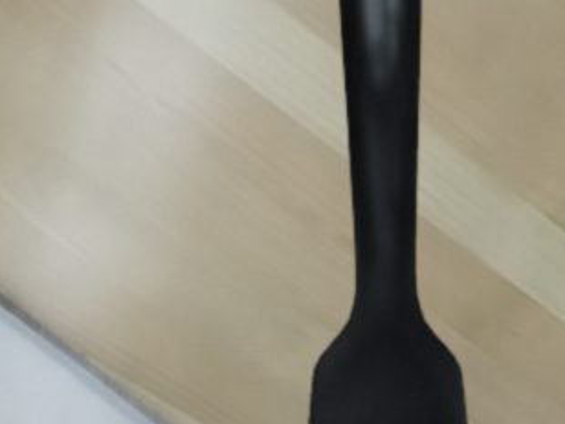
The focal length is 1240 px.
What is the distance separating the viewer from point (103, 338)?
0.417 m

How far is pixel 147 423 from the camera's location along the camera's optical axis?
42.6 cm

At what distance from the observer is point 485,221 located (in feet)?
1.438

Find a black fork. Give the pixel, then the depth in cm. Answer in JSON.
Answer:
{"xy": [375, 410], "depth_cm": 19.8}

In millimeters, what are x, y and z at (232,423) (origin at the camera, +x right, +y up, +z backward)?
(-18, -75, -439)

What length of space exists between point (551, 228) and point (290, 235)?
9.7 cm

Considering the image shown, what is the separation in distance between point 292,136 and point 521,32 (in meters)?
0.087

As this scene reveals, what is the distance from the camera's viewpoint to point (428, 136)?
1.388 ft

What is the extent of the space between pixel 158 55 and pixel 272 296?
93 millimetres

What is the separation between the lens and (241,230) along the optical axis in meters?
0.417

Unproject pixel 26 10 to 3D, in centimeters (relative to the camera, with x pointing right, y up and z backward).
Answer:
(-7.8, 6.1, -37.9)

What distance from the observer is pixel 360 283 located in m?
0.202

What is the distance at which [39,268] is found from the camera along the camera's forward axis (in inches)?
15.94

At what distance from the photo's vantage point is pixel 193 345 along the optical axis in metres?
0.426
